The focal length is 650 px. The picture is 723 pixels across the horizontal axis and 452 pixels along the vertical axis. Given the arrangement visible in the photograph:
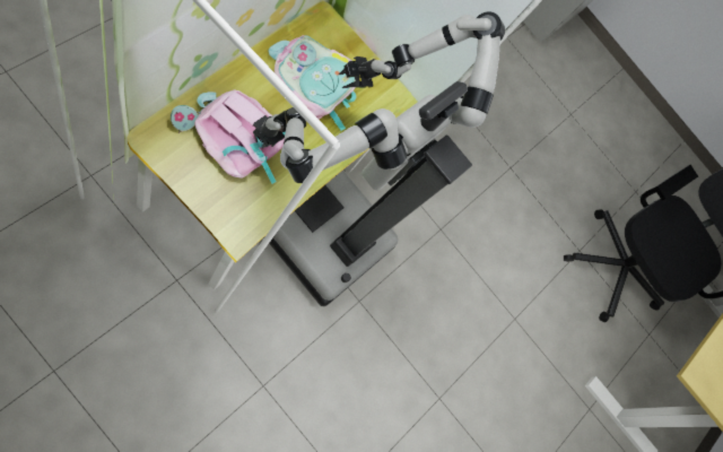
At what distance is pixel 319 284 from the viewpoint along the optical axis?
2.872 metres

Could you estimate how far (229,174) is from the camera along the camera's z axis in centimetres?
227.2

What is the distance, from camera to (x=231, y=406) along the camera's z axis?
2.791m

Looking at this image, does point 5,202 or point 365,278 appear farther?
point 365,278

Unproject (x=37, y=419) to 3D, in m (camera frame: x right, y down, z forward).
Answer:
(-1.265, 0.757, 2.545)

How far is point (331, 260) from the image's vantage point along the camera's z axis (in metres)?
2.910

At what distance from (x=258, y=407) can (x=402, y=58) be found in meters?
1.626

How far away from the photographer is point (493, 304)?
3347 millimetres

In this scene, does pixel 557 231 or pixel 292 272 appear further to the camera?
pixel 557 231

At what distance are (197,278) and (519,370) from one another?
165.1 cm

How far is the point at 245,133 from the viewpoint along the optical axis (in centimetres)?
230.2

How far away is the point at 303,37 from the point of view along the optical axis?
2521 mm

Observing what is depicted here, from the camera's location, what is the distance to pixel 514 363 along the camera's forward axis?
3290 millimetres

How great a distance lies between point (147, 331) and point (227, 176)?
89.3cm

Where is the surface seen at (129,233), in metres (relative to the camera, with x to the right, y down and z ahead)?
(-1.020, 0.032, 2.861)

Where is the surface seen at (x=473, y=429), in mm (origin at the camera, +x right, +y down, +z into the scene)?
(538, 976, 3117)

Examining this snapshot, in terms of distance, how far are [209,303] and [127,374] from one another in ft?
1.462

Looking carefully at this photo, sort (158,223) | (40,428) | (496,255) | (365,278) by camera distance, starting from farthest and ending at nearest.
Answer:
(496,255), (365,278), (158,223), (40,428)

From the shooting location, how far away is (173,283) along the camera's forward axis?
2861mm

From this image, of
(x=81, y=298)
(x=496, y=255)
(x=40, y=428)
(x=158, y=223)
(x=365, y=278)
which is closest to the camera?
(x=40, y=428)

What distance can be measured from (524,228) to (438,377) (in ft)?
3.192

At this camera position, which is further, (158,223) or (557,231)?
(557,231)

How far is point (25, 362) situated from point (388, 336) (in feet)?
5.097
